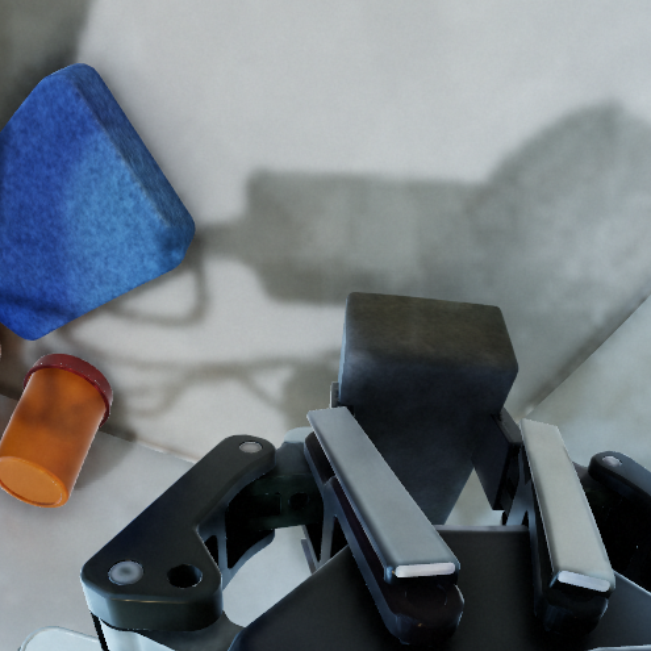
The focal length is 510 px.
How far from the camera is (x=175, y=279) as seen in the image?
0.608ft

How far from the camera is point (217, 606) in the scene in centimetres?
7.2

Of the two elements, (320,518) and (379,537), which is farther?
(320,518)

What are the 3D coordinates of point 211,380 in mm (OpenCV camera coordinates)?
(-50, 24, 218)

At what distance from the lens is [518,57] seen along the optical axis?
134 millimetres

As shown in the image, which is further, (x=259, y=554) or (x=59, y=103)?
(x=259, y=554)

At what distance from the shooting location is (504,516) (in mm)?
128

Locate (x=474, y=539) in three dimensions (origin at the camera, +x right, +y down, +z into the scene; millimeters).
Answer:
(29, 40, 89)

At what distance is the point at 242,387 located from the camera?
0.220m

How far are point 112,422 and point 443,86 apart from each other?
0.686ft

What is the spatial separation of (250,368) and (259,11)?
0.457ft

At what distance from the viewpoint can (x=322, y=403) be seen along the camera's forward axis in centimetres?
22.6

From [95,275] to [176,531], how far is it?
0.349 ft

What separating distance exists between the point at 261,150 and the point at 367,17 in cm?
5.3

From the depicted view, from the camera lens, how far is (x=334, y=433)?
4.26 inches

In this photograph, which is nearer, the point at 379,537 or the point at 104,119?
the point at 379,537

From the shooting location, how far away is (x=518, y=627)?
0.066 m
